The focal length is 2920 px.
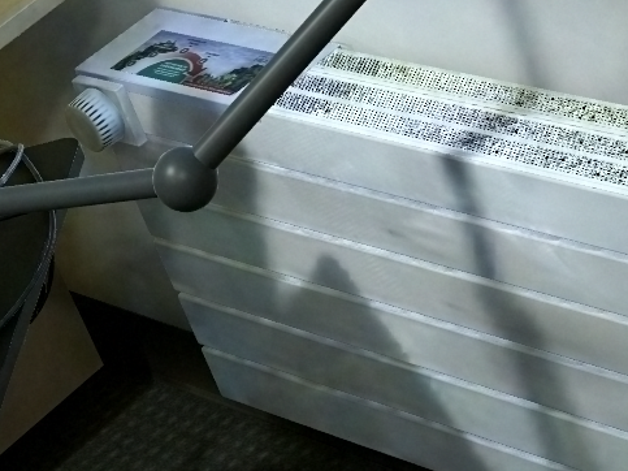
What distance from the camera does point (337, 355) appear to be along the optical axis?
304.3 cm

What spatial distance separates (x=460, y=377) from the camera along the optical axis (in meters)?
2.88

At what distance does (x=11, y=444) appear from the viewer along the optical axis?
352.3 cm

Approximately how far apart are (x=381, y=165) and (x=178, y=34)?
403 millimetres

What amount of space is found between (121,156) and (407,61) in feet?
1.35

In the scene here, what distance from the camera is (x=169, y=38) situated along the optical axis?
120.83 inches

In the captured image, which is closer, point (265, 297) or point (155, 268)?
point (265, 297)

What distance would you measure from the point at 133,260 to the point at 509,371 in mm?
868

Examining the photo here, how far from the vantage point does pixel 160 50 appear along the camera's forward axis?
3053 millimetres

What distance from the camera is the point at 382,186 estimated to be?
109.31 inches

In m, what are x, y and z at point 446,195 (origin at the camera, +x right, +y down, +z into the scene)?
(0.123, -0.037, 2.704)

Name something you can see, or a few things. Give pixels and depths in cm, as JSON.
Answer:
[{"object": "thermostat knob", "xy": [89, 126], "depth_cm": 304.2}]

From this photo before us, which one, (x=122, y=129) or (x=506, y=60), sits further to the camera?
(x=122, y=129)

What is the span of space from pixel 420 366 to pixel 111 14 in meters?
0.59

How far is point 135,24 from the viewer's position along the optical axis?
10.268 ft

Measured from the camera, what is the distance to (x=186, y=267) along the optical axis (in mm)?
3174

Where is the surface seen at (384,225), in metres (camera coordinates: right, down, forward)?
(0.068, -0.009, 2.818)

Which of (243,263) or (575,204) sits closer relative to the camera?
(575,204)
